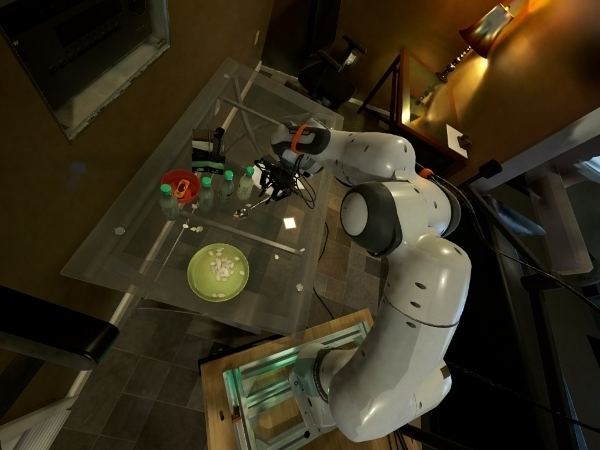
**Question:** Looking from the camera, how much further away is the office chair seen at [318, 37] than the green plate seen at [197, 281]?
**Answer:** About 45.8 inches

**Question:** camera to the box seen at [206, 159] distance pls
**Answer:** About 32.3 inches

**Question:** What is the depth separation between pixel [453, 256] and the bottle seen at [170, 207], the farther of the two?
**Answer:** About 14.9 inches

**Question:** Let me know the depth of pixel [412, 237].
**Answer:** About 13.3 inches

**Question:** Which of these is closer to the viewer: pixel [452, 126] or pixel [348, 169]?
**Answer:** Pixel [348, 169]

**Question:** Checking: how far is pixel [14, 303] from my camera right now?
**Answer:** About 7.9 inches

**Question:** i need the depth for pixel [312, 391]
**Answer:** About 23.9 inches

